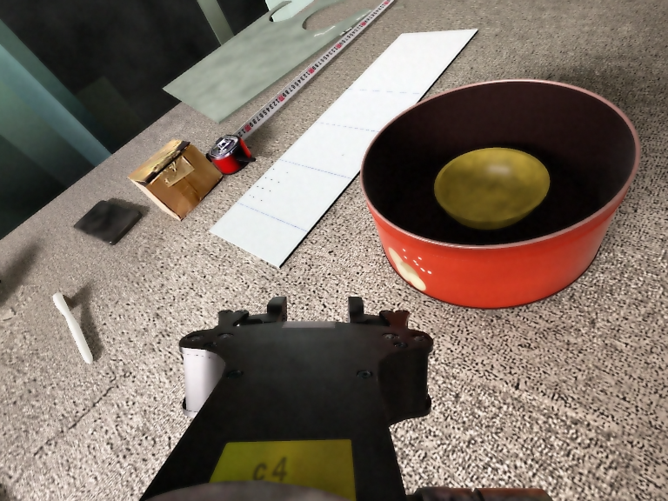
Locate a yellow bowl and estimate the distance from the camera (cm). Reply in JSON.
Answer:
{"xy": [498, 185], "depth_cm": 36.5}

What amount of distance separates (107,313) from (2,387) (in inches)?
6.14

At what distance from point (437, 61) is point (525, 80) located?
294 millimetres

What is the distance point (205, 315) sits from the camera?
399mm

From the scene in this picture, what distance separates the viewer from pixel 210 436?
68 mm

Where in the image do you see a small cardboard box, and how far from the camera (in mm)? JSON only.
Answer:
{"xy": [180, 179], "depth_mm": 520}

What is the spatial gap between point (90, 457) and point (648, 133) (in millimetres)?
664

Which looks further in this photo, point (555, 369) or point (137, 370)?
point (137, 370)

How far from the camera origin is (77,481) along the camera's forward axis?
0.324m

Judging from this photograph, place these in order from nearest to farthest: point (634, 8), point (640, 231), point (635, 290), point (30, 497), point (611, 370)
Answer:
1. point (611, 370)
2. point (635, 290)
3. point (640, 231)
4. point (30, 497)
5. point (634, 8)

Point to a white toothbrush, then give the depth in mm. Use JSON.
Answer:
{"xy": [64, 306], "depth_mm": 472}

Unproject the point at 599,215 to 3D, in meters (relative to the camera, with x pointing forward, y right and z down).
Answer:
(0.220, 0.175, -0.023)

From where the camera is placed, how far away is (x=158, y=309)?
43.1 cm

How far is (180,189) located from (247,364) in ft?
1.615

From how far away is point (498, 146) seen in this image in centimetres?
39.1

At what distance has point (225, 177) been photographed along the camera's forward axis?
0.572 meters

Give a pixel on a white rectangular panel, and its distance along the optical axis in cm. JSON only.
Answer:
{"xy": [305, 192], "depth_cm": 46.9}

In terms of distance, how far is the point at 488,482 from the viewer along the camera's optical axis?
0.745 feet

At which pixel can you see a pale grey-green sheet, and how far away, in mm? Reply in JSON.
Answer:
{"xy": [257, 58], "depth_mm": 858}

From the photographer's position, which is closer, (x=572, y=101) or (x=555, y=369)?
(x=555, y=369)

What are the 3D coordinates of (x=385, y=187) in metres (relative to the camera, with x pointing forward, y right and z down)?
(0.387, 0.060, -0.073)

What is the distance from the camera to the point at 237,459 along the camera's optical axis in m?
0.061
